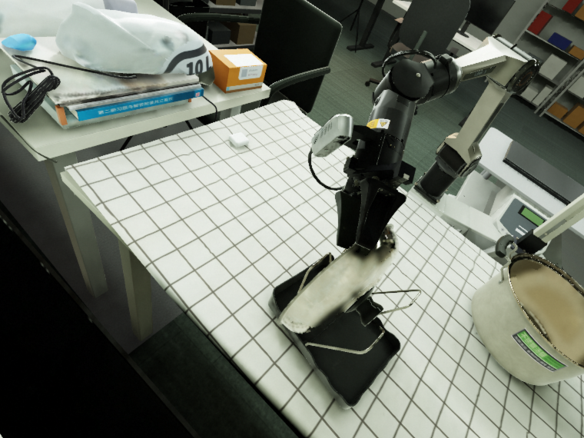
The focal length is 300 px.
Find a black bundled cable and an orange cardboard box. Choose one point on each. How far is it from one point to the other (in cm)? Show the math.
Black bundled cable: at (31, 98), depth ≈ 52.1 cm
Orange cardboard box: at (247, 66), depth ≈ 84.7 cm
Offset in the image plane ≈ 33.3 cm
Depth offset = 84.7 - 52.1 = 32.6 cm
Distance = sqrt(offset in the image plane^2 + depth offset^2) = sqrt(33.3^2 + 32.6^2) = 46.6 cm
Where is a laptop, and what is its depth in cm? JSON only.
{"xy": [536, 170], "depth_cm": 111.9}
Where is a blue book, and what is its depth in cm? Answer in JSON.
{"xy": [156, 100], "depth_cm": 66.1}
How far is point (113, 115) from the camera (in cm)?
63.3
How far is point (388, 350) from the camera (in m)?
0.51
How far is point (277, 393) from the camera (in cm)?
41.2
